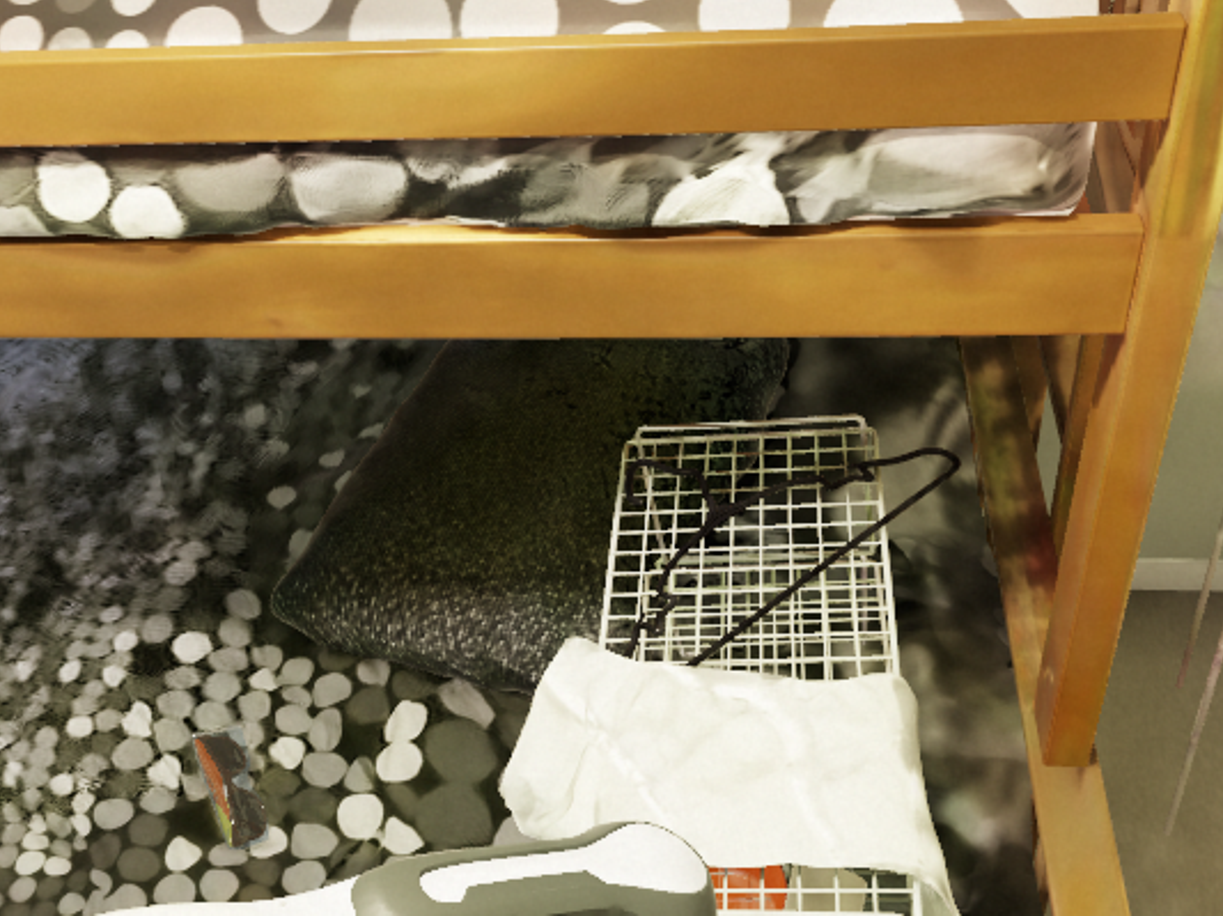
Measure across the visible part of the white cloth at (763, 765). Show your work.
Real span ~ 33.1 cm
Edges: (527, 719), (926, 798)
Span in the image = sqrt((926 - 527)**2 + (798 - 719)**2) = 407 px
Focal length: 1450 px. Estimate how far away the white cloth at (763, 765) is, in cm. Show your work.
Distance = focal length * real span / span in the image = 1450 * 33.1 / 407 = 117.9 cm
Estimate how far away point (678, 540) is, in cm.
173.8
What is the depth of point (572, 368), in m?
1.86
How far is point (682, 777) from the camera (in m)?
1.12
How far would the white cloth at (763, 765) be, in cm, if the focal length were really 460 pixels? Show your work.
Distance = focal length * real span / span in the image = 460 * 33.1 / 407 = 37.4 cm
